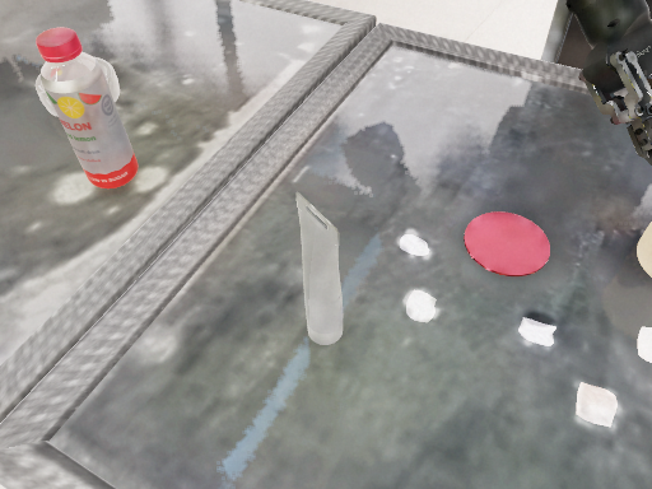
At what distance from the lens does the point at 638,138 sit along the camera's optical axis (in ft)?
1.465

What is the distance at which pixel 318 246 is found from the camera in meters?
0.406

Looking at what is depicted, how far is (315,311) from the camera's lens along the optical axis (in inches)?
18.09

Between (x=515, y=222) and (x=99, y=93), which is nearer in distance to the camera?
(x=99, y=93)

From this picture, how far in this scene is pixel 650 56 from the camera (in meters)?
0.439

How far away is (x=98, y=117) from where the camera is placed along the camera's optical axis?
559 millimetres

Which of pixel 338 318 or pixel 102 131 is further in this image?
pixel 102 131

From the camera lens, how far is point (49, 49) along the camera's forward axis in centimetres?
50.2

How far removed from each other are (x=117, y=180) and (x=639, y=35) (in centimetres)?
54.4

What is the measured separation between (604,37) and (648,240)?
215mm

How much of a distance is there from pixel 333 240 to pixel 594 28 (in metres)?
0.284

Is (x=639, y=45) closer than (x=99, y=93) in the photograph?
Yes

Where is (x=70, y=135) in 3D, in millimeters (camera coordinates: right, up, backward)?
(-276, 118, -573)

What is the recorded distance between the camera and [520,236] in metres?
0.578

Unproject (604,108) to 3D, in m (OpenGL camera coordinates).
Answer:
(0.236, 0.115, -0.449)

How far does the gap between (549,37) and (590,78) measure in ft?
1.523

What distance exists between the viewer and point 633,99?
1.393ft
